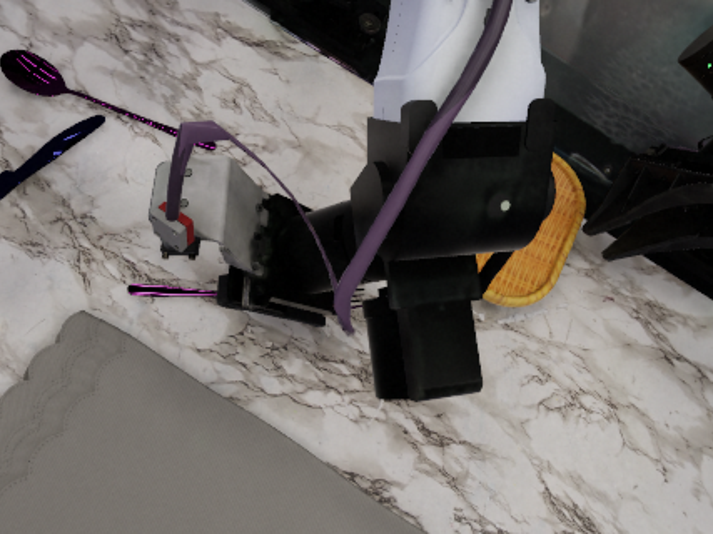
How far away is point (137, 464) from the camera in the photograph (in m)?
0.391

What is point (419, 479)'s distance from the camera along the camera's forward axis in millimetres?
439

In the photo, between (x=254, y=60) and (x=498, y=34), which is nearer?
(x=498, y=34)

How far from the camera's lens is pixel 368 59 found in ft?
1.881

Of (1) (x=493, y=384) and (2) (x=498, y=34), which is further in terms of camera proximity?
(1) (x=493, y=384)

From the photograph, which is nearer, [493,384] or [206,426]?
[206,426]

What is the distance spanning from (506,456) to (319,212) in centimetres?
30.5

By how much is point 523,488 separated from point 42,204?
515 mm

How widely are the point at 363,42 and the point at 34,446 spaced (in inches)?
19.75

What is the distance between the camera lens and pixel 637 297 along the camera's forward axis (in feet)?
1.809

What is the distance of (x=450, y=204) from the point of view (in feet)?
0.671

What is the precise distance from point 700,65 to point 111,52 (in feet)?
1.843

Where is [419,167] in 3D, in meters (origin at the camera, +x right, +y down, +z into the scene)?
(0.024, -0.037, 0.185)

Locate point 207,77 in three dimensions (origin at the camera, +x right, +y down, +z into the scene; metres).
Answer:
(-0.160, -0.204, 0.522)

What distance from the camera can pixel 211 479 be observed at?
1.310 ft

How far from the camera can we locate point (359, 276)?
0.194 m

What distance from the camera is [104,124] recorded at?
1.575ft
